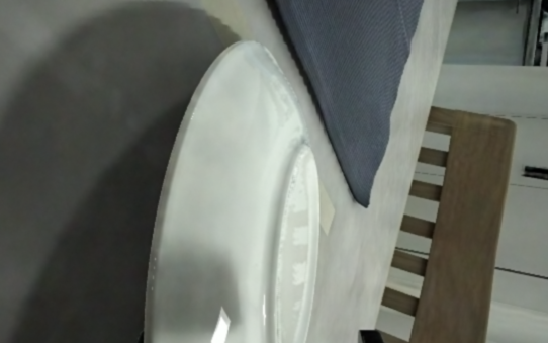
[request] Which is closer to the camera if you compare the chair at (456, 302) and the surface at (365, 339)? Reply in plain English.
[reply] The surface at (365, 339).
[request] depth from camera for the white plate at (234, 140)
Reply in plain English.
[reply] About 15.7 centimeters.
[request] Guess how far the surface at (490, 287) is from the lens. Reply in plain English.
[reply] About 68.7 centimeters.
[request] Give me the depth of the dark blue table mat at (320, 3). Reply in plain English.
[reply] It's roughly 31.2 centimeters from the lens.
